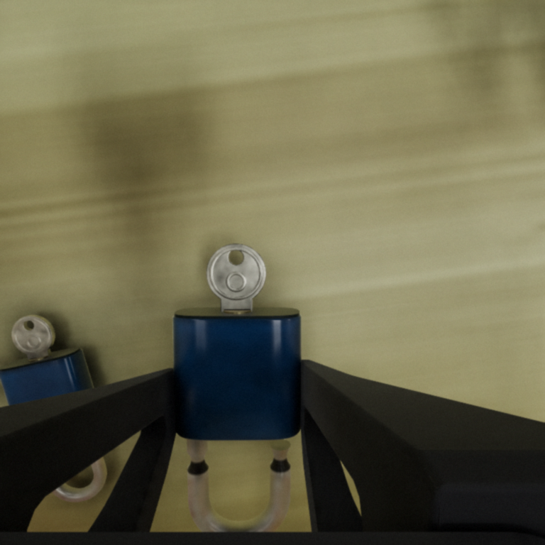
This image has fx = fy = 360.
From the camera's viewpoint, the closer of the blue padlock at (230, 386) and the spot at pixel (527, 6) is the blue padlock at (230, 386).
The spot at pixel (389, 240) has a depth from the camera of 14.5 cm.
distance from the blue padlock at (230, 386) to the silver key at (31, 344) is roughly 8.9 cm
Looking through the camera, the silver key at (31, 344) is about 13.5 cm away.
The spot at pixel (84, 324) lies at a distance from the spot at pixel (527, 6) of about 20.8 cm.
